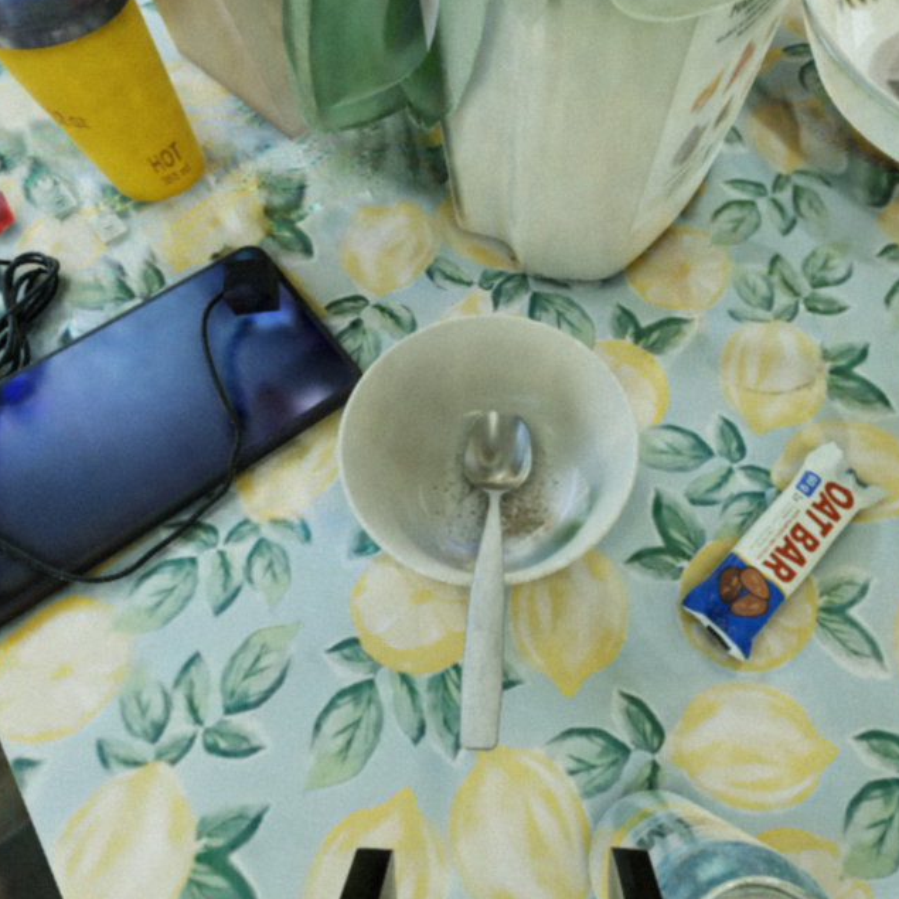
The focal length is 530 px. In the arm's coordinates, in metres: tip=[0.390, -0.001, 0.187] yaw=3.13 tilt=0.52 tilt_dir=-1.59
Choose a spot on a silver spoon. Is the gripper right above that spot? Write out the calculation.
Silver spoon: at (494, 446)
Going straight down, the gripper lands at: (504, 767)
Error right in the image ~ -0.007 m
Error up in the image ~ 0.177 m
Image right, in the arm's axes = (cos(yaw), sin(yaw)) = (cos(3.13), sin(3.13)) = (-1.000, 0.012)
Image up, in the arm's axes = (-sin(yaw), cos(yaw)) = (-0.012, -1.000)
Move = error right * image right + error up * image up = -0.007 * (-1.000, 0.012) + 0.177 * (-0.012, -1.000) = (0.005, -0.177) m
Target = tip + move = (0.390, -0.001) + (0.005, -0.177) = (0.395, -0.178) m
Length of the move = sqrt(0.005**2 + (-0.177)**2) = 0.177 m
Lined up (within 0.02 m)? 0.177 >= 0.02, so no
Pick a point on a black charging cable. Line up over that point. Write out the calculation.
Black charging cable: at (242, 292)
Going straight down, the gripper lands at: (504, 767)
Error right in the image ~ -0.166 m
Error up in the image ~ 0.274 m
Image right, in the arm's axes = (cos(yaw), sin(yaw)) = (cos(3.13), sin(3.13)) = (-1.000, 0.012)
Image up, in the arm's axes = (-sin(yaw), cos(yaw)) = (-0.012, -1.000)
Move = error right * image right + error up * image up = -0.166 * (-1.000, 0.012) + 0.274 * (-0.012, -1.000) = (0.163, -0.276) m
Target = tip + move = (0.390, -0.001) + (0.163, -0.276) = (0.553, -0.277) m
Length of the move = sqrt(0.163**2 + (-0.276)**2) = 0.321 m
Lined up to begin with (within 0.02 m)? 0.321 >= 0.02, so no
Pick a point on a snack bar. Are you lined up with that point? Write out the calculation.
Snack bar: at (789, 561)
Going straight down, the gripper lands at: (504, 767)
Error right in the image ~ 0.156 m
Error up in the image ~ 0.106 m
Image right, in the arm's axes = (cos(yaw), sin(yaw)) = (cos(3.13), sin(3.13)) = (-1.000, 0.012)
Image up, in the arm's axes = (-sin(yaw), cos(yaw)) = (-0.012, -1.000)
Move = error right * image right + error up * image up = 0.156 * (-1.000, 0.012) + 0.106 * (-0.012, -1.000) = (-0.157, -0.104) m
Target = tip + move = (0.390, -0.001) + (-0.157, -0.104) = (0.233, -0.105) m
Length of the move = sqrt((-0.157)**2 + (-0.104)**2) = 0.188 m
Lined up (within 0.02 m)? 0.188 >= 0.02, so no
